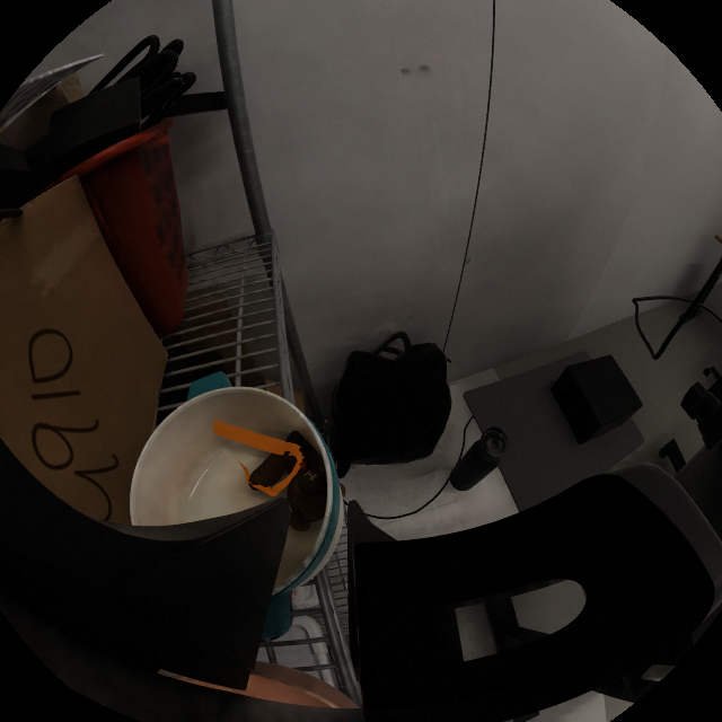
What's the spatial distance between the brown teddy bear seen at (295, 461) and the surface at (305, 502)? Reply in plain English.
I'd say 2.8 cm.

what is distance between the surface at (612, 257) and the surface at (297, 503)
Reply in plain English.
Close to 135.7 cm.

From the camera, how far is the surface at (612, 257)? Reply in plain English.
Looks like 86.8 cm.

